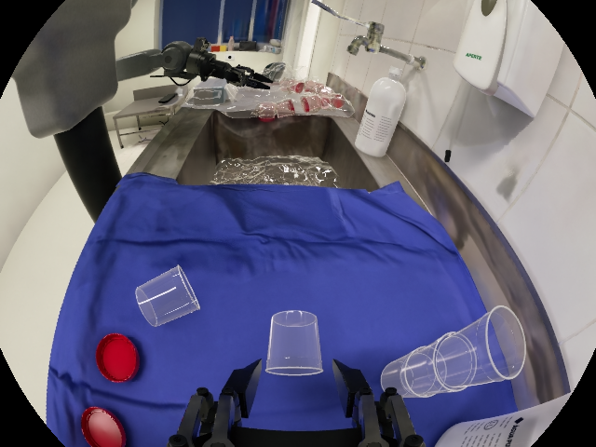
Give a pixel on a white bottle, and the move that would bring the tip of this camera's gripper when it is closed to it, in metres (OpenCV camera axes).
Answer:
(393, 94), offset (0.210, -0.391, 0.250)

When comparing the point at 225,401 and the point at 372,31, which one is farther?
the point at 372,31

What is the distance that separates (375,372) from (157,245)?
11.91 inches

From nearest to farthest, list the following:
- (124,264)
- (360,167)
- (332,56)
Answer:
(124,264) → (360,167) → (332,56)

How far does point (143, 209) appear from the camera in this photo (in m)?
0.29

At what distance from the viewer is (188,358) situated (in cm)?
17.1

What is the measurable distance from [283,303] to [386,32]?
2.426ft

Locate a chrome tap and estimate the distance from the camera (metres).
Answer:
(370, 47), 0.326 metres

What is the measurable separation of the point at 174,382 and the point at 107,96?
0.52 metres

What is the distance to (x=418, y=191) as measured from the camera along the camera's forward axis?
43.2 cm

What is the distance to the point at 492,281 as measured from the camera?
0.24 metres

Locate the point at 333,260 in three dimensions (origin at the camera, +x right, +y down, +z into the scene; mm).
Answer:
(46, 48, 283)

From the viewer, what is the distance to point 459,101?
283 millimetres

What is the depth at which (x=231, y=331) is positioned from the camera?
0.659 ft

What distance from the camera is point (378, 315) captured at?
0.24m

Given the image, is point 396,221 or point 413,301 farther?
point 396,221

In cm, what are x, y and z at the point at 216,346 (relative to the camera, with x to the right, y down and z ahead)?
(-8.0, 12.2, 18.6)

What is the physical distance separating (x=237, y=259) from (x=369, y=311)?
0.17m

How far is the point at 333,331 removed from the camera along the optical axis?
0.710 ft
